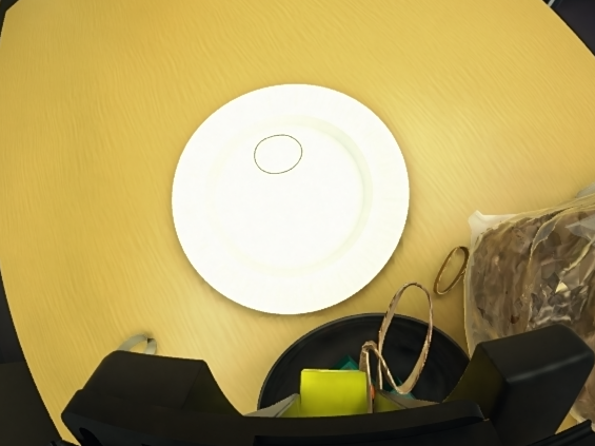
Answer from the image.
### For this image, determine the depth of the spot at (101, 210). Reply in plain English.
I'd say 30.9 cm.

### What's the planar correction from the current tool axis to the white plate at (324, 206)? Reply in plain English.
Shift 0.1 cm left and 3.5 cm up.

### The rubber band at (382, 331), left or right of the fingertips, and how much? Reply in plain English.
It's 2.3 cm right.

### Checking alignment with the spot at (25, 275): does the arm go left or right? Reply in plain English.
Hmm, left.

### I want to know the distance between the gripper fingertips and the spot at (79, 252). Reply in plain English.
Distance is 33.4 cm.

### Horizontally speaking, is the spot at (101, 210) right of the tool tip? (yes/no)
No

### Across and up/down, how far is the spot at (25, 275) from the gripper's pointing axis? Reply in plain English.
The alignment correction needed for the spot at (25, 275) in the end effector's frame is 38.9 cm left and 4.6 cm down.

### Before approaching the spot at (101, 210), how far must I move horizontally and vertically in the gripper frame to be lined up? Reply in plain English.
To line the gripper up with the spot at (101, 210) in its own frame, it should move 25.5 cm left and 3.0 cm up.

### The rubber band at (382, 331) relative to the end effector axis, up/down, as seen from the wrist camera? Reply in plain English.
I'd say 2.9 cm up.

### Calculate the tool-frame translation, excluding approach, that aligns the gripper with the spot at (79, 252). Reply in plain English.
The gripper should go 28.4 cm left and 1.3 cm down.

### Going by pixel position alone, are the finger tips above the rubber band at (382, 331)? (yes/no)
No.

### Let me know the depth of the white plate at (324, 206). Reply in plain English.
Roughly 31.4 cm.

